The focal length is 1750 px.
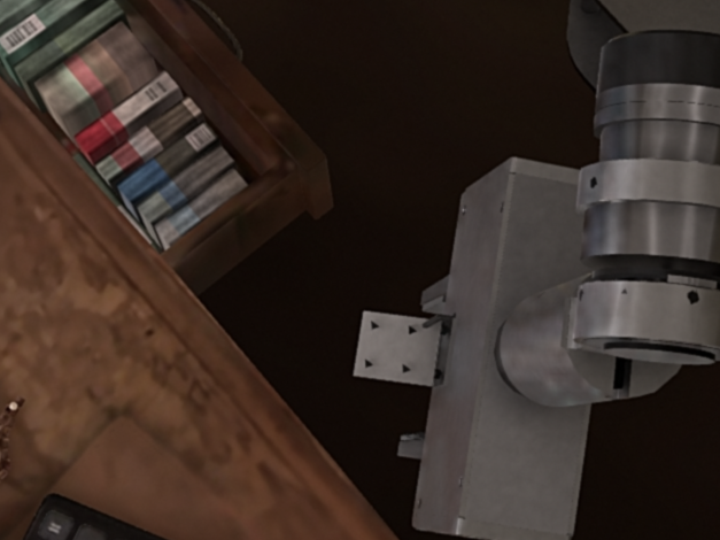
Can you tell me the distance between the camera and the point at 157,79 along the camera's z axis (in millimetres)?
1268

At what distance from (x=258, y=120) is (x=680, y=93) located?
2.460 ft

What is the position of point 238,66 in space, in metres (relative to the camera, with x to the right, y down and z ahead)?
(-0.087, -0.145, 1.245)

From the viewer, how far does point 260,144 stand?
1.233 metres

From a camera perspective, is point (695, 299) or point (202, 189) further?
point (202, 189)

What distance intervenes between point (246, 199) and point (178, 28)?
139mm

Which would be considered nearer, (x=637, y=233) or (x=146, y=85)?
(x=637, y=233)

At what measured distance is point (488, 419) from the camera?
2.114ft

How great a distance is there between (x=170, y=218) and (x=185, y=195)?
0.020 m

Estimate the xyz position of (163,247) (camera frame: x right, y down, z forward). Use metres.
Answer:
(-0.143, -0.016, 1.277)

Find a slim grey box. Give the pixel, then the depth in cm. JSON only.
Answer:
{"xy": [202, 171], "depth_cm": 124.3}

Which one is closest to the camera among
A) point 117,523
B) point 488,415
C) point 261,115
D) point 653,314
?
point 653,314

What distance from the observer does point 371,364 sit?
28.30 inches

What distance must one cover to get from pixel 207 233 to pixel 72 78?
0.165 metres

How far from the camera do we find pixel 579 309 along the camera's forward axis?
0.517 m

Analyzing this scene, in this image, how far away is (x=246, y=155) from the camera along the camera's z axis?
129.2cm

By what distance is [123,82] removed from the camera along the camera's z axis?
4.181 feet

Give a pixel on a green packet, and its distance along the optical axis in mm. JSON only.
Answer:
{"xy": [64, 39], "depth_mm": 1282}

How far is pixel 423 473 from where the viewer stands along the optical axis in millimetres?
713
